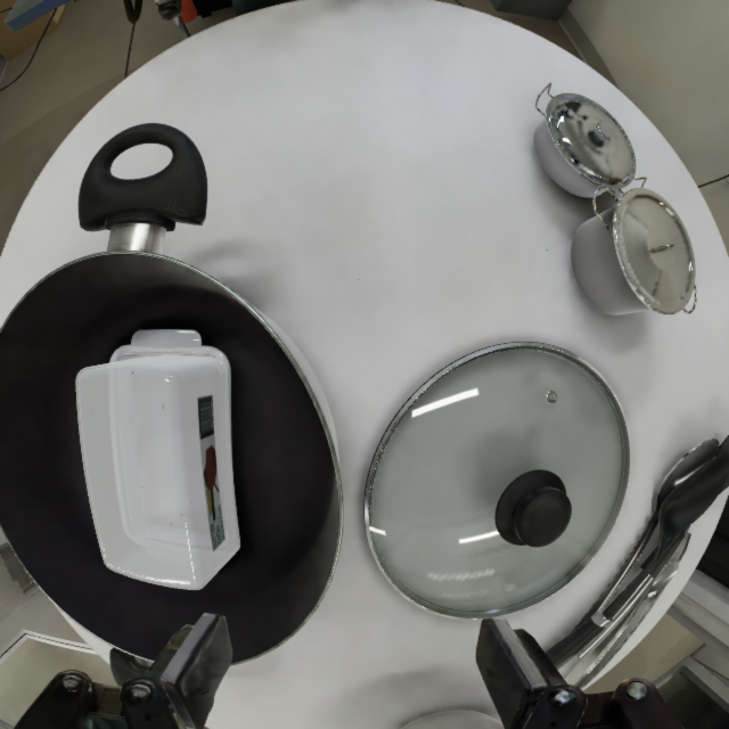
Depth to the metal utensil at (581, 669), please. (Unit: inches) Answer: 10.6
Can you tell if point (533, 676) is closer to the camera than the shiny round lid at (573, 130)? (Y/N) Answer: Y
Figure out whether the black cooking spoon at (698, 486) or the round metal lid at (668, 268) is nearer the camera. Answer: round metal lid
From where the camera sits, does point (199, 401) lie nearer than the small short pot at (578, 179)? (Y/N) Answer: Y
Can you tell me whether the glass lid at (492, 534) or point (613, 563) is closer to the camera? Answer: glass lid at (492, 534)
